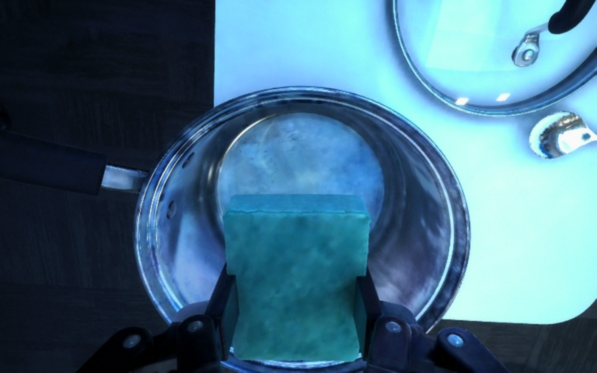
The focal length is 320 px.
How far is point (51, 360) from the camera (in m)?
1.126
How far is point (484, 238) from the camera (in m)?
0.279
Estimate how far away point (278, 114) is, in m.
0.238
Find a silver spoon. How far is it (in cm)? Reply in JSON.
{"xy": [570, 137], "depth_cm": 24.8}
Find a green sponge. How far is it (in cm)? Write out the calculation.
Location: (285, 287)
Edge pixels: (236, 278), (355, 278)
Span in pixels = 355 - 236 = 119 px
Actual span ~ 5.2 cm
Depth = focal length * actual span / span in pixels = 320 * 5.2 / 119 = 14.0 cm
